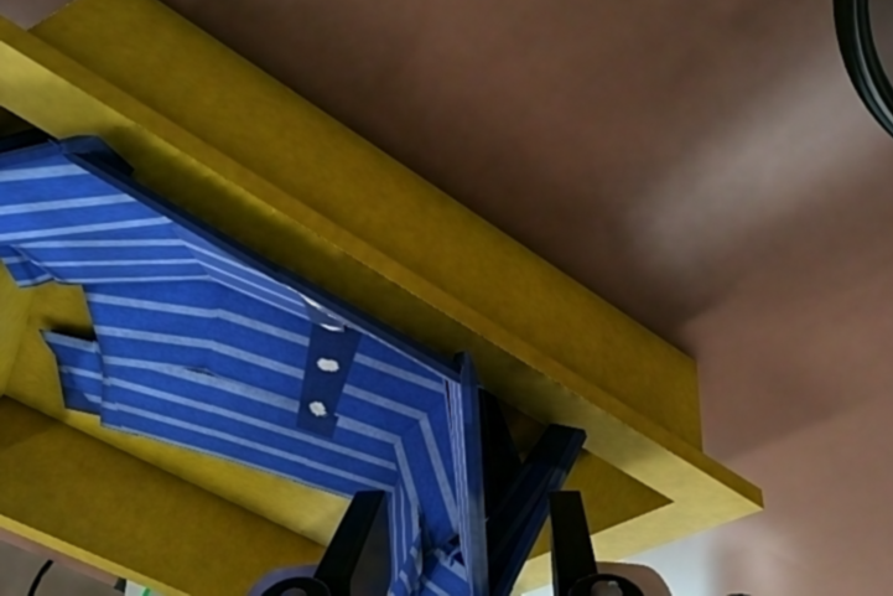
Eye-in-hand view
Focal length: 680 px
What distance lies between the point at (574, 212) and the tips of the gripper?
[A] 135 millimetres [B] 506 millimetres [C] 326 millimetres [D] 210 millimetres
A
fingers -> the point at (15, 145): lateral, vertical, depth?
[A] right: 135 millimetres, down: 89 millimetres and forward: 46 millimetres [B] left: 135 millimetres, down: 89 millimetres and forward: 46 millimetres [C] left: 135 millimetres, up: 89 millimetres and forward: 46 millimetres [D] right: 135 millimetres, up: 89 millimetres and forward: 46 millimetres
C
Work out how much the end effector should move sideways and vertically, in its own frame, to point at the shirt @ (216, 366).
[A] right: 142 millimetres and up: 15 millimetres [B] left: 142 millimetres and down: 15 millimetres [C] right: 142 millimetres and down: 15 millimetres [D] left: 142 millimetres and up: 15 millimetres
B
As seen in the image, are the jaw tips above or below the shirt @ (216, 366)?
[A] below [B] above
A
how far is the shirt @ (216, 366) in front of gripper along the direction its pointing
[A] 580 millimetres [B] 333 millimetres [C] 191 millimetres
C
